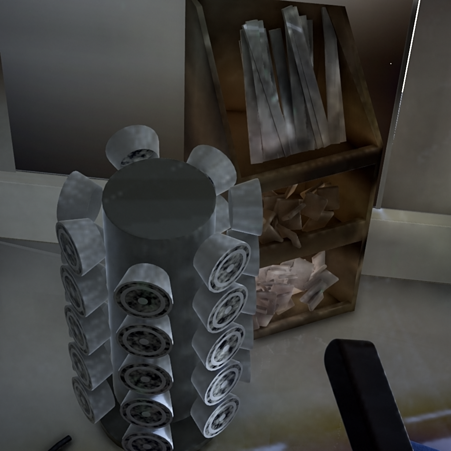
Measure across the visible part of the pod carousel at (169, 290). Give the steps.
Real size ≈ 19.4 cm
Edges: (62, 282), (256, 297)
Size in the image = √((256 − 62)² + (297 − 282)²) = 195 px
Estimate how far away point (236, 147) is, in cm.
127.0
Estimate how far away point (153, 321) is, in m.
1.10
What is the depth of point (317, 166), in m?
1.24
